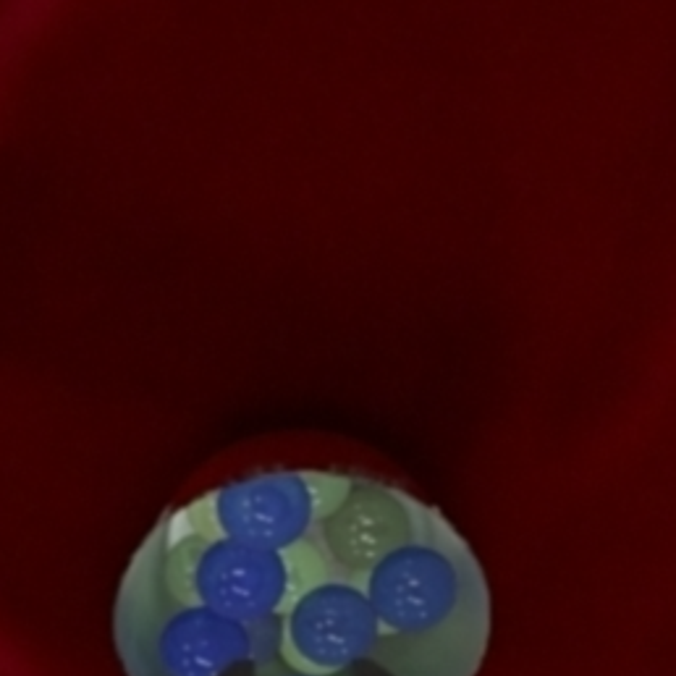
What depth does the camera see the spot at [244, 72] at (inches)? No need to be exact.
Roughly 5 inches.
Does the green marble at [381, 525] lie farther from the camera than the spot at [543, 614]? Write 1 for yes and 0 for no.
0
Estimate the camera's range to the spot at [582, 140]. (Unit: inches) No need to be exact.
Roughly 5 inches.
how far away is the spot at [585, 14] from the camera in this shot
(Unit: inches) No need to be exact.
Roughly 5 inches.
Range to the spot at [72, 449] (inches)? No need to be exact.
Roughly 5 inches.
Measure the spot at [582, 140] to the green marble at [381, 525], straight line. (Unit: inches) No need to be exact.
Roughly 3 inches.
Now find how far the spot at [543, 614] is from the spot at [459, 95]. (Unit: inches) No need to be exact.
Roughly 4 inches.
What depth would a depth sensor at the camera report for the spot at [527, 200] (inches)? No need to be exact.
Roughly 5 inches.
